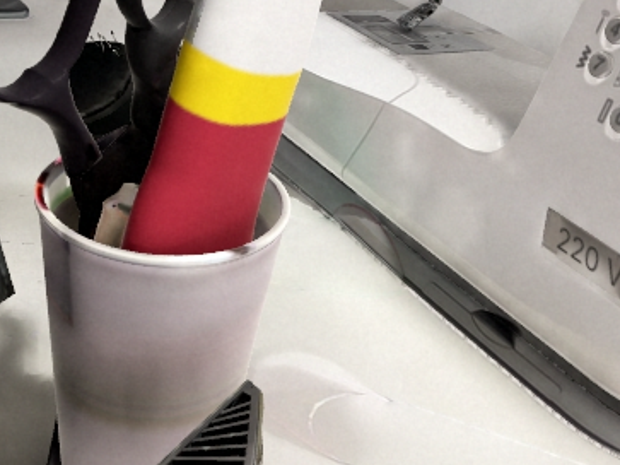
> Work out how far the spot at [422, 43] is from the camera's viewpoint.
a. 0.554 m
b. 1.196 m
a
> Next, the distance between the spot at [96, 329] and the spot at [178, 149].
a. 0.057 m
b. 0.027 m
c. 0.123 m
a
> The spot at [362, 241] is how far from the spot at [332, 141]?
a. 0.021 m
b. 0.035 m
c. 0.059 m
c
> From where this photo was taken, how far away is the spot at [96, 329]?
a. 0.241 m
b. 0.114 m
a
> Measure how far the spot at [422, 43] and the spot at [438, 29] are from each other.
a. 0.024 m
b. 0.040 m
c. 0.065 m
b
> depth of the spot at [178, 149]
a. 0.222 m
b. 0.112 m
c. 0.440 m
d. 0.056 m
a
